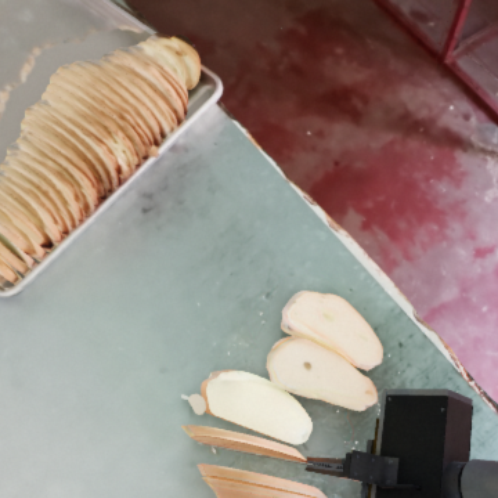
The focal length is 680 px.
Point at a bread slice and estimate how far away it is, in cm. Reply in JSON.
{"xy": [235, 440], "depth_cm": 73.1}
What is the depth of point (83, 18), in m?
1.06
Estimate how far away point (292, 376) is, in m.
0.80
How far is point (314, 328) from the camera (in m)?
0.81
